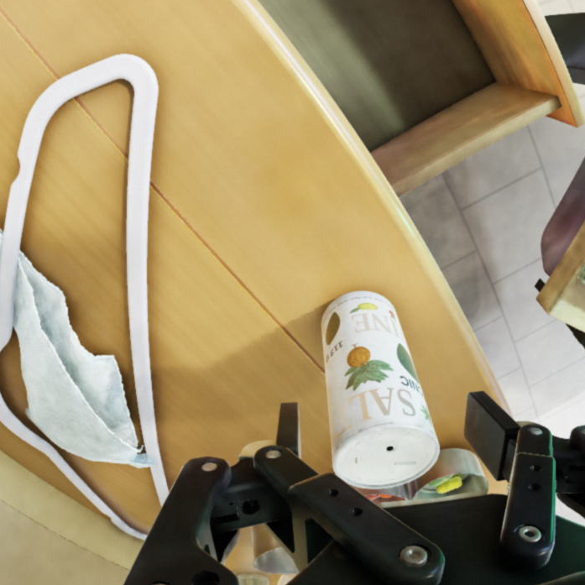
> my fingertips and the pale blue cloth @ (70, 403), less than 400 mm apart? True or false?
true
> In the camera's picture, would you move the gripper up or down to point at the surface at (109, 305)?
Camera frame says up.
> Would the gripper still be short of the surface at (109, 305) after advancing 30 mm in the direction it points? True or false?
true
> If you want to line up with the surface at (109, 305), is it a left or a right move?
Left.
